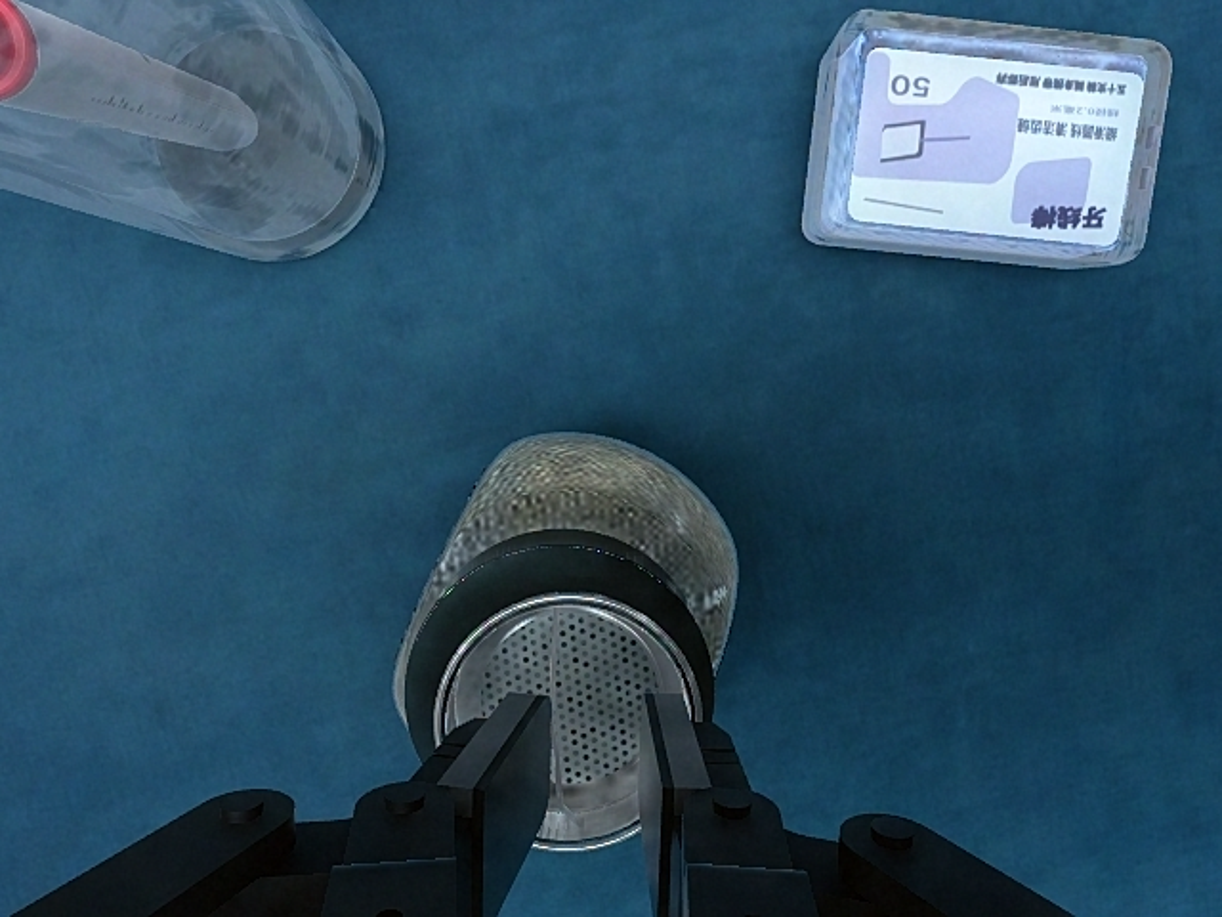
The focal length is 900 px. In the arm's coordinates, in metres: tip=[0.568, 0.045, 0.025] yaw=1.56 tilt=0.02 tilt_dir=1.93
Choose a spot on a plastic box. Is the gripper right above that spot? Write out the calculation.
Plastic box: at (995, 113)
Spot straight below the gripper: (587, 688)
Error right in the picture ~ 0.105 m
Error up in the picture ~ 0.134 m
Picture right, in the arm's axes = (cos(yaw), sin(yaw)) = (cos(1.56), sin(1.56)) = (0.011, 1.000)
Picture up, in the arm's axes = (-sin(yaw), cos(yaw)) = (-1.000, 0.011)
Move = error right * picture right + error up * picture up = 0.105 * (0.011, 1.000) + 0.134 * (-1.000, 0.011) = (-0.133, 0.106) m
Target = tip + move = (0.568, 0.045) + (-0.133, 0.106) = (0.435, 0.151) m
Distance to move = sqrt((-0.133)**2 + 0.106**2) = 0.170 m
Lined up (within 0.02 m)? 0.170 >= 0.02, so no
